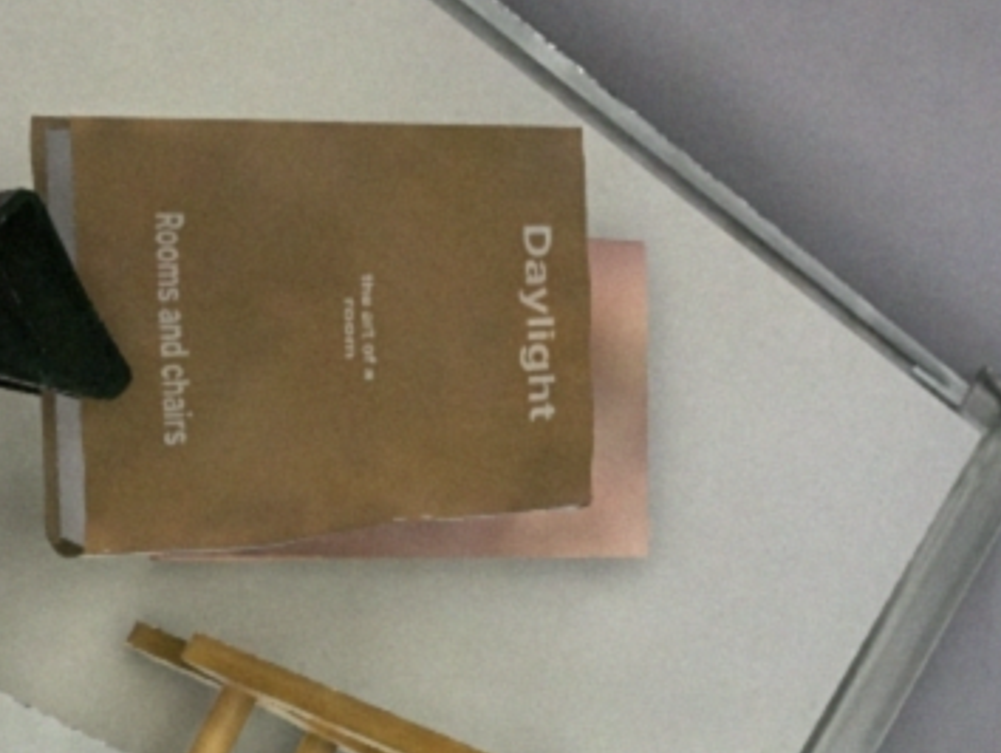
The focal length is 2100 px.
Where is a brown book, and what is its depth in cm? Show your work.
Location: (405, 343)
Opposite edges: (307, 121), (322, 534)
Apparent size = sqrt((322 - 307)**2 + (534 - 121)**2) = 413 px
Real size ~ 15.1 cm
Depth = focal length * real size / apparent size = 2100 * 15.1 / 413 = 76.8 cm
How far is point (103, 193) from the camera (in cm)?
71.8
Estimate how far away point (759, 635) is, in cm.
101.5
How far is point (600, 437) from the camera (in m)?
0.954
